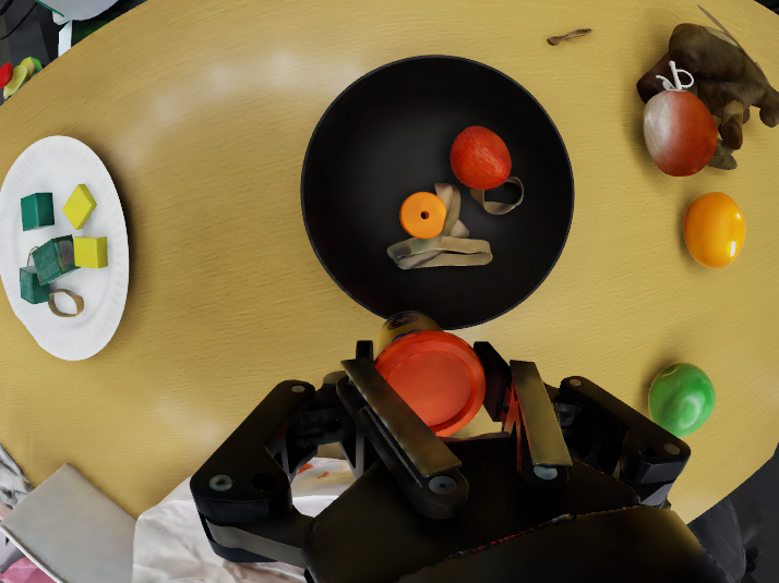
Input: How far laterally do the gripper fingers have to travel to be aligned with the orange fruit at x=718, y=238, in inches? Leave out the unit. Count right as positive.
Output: 11.9
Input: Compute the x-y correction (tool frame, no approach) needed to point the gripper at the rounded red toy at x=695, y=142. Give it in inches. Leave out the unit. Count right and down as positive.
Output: 9.4, -5.7
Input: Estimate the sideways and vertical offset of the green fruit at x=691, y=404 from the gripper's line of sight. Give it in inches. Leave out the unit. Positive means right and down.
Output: 11.6, 3.7
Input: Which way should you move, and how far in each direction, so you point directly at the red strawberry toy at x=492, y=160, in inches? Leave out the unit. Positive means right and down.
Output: 2.2, -4.0
